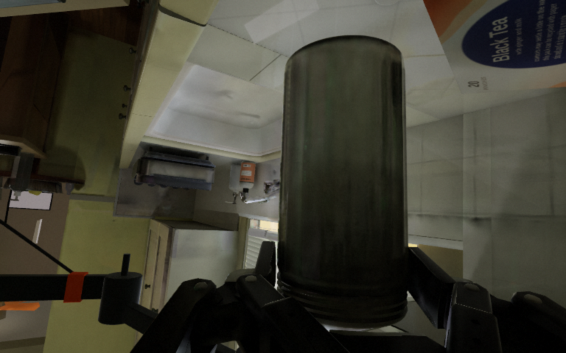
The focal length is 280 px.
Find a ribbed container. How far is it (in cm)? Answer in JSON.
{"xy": [326, 226], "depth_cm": 12.6}
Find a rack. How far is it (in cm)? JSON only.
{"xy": [153, 181], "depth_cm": 115.0}
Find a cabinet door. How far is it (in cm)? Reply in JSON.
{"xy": [151, 256], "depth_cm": 186.8}
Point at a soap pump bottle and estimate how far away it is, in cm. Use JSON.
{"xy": [247, 184], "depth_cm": 131.5}
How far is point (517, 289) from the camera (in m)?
0.463
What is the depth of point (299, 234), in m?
0.133
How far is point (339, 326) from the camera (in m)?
0.122
